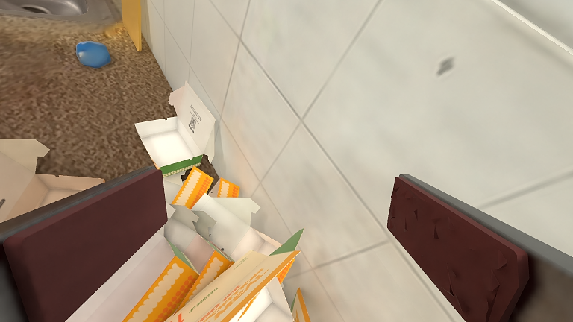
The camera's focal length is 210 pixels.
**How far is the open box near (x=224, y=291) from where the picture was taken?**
about 273 millimeters

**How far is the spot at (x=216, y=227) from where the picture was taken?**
about 435 millimeters

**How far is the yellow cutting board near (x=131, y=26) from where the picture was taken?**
about 797 millimeters

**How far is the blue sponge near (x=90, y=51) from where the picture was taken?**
about 692 millimeters

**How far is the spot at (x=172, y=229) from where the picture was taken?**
about 395 millimeters

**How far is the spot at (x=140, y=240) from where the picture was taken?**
about 66 millimeters

